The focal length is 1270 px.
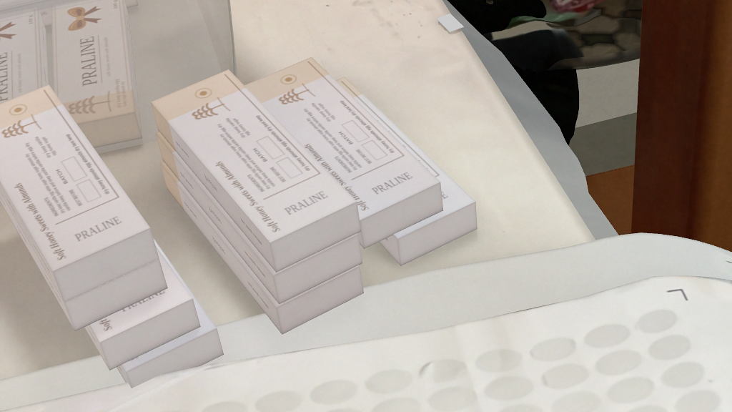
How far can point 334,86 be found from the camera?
77.8cm

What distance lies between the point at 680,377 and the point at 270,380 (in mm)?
205

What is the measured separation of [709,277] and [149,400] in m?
0.303

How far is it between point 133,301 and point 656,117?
591mm

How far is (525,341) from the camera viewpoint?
65.2 centimetres

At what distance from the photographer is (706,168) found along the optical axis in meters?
1.029

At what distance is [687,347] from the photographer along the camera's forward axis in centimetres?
63.9

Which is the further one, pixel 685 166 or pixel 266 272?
pixel 685 166

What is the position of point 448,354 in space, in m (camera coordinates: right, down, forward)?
(0.042, 0.076, 0.651)

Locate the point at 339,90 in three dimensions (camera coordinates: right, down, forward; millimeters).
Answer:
(-16, -70, 774)

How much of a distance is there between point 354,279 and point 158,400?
0.124 metres

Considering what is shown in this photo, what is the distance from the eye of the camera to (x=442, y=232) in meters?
0.718

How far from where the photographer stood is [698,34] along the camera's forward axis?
0.964 metres

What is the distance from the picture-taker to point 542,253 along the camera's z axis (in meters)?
0.710

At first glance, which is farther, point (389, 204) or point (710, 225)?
point (710, 225)

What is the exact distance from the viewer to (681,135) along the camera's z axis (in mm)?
1047

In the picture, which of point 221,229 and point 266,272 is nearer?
point 266,272
